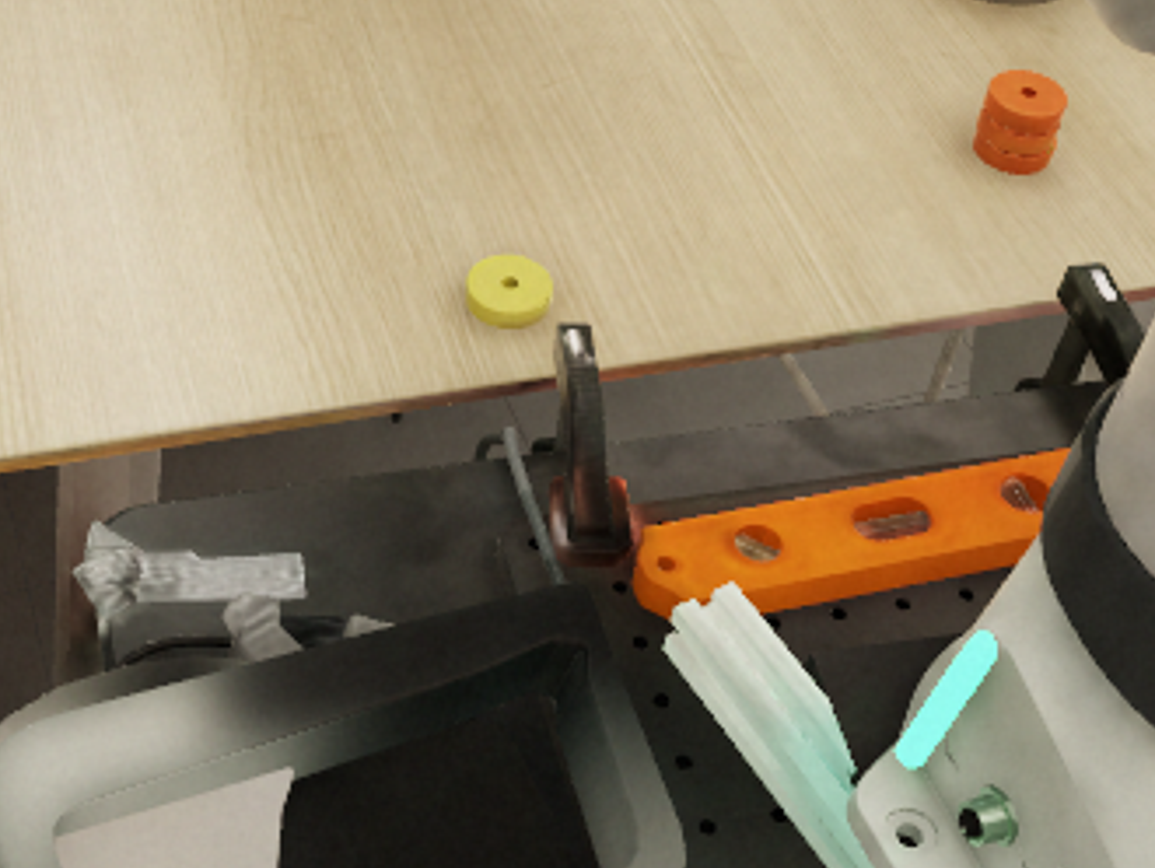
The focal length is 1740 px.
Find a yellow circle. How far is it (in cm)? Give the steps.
Pixel: (516, 299)
Endpoints: (466, 292), (552, 292)
Apparent size = 552 - 466 = 86 px
True size ~ 3.6 cm
Distance = focal length * true size / apparent size = 1740 * 3.6 / 86 = 72.8 cm
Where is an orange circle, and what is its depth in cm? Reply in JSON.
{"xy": [1034, 92], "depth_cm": 80.3}
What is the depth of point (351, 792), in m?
0.511
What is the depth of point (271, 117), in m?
0.814
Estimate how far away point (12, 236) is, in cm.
75.2
